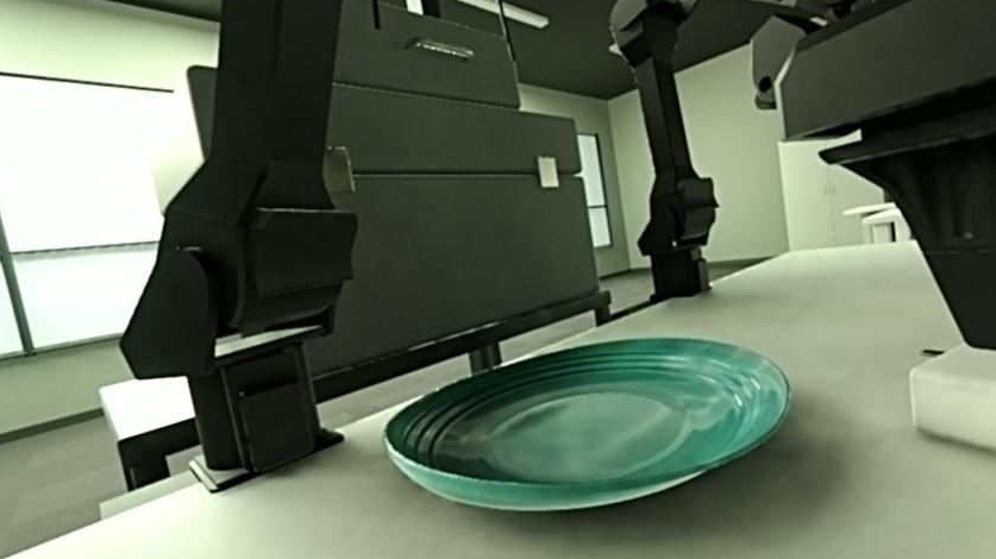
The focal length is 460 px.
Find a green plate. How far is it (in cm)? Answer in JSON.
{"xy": [471, 451], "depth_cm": 21.5}
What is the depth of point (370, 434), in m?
0.27
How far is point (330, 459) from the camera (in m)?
0.24
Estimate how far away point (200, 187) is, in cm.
22.0
